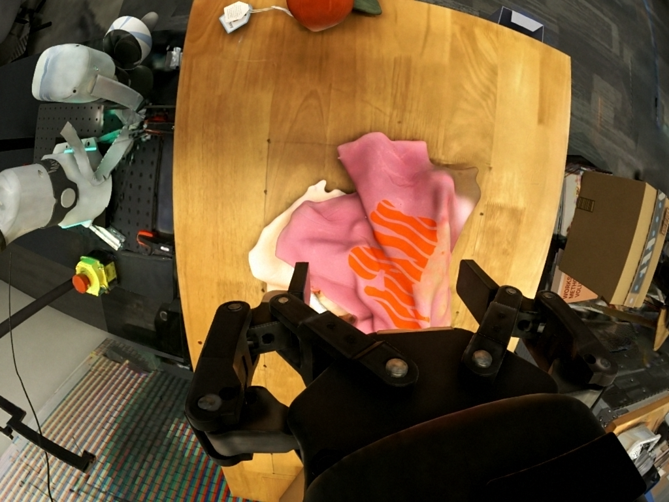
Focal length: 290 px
**In gripper coordinates, how is the leafy red produce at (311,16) offset from the fingertips (metres)? Round it. Just the number. Positive means right and up and forward.**
[-0.05, 0.22, 0.18]

**Robot, how far forward along the tool axis is the surface at (453,253) from your fingertips (metres)? Round it. Just the number.**
0.21

**Looking at the image, how far left or right of the fingertips is the surface at (466,322) (metres)? Round it. Just the number. Use signs: + is right.**
0.19

**So is the surface at (270,365) left of the fingers, or right of them?**
left

**Relative to the gripper, how far over to the left or right is the surface at (453,253) (metres)? Round it. Just the number. Count right as positive.**
0.14

